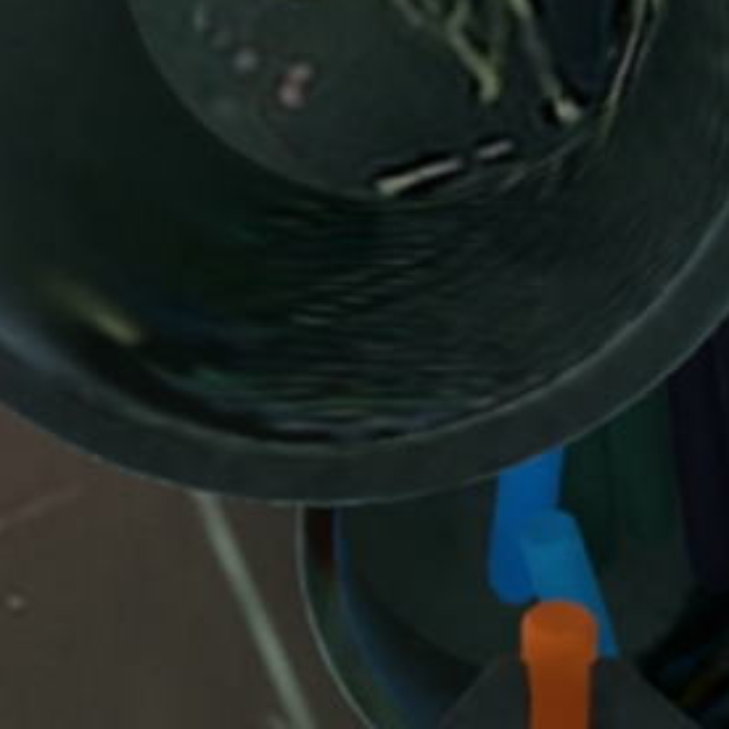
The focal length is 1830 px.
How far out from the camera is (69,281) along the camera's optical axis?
0.133m

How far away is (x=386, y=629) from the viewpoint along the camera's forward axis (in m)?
0.210

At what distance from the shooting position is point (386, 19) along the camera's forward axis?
18.6 centimetres

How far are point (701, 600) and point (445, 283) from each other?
0.075 meters

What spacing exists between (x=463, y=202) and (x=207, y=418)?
0.263 feet

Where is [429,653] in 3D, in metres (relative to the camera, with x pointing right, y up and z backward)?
(0.008, -0.034, -0.216)

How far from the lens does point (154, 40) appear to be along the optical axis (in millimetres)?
197

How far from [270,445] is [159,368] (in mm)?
16

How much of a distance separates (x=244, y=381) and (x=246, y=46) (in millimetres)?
67

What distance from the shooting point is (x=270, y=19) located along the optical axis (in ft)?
0.613

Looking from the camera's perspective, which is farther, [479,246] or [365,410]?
[479,246]

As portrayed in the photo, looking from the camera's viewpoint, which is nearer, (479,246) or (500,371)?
(500,371)

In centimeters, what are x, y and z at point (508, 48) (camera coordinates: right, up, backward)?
(1.5, 3.2, -18.7)

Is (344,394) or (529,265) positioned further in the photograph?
(529,265)

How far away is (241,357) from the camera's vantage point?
0.136 m

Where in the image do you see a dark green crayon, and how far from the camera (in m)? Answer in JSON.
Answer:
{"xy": [637, 482], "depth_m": 0.206}

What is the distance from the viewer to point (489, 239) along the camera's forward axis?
17.1 centimetres

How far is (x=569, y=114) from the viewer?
0.652 feet
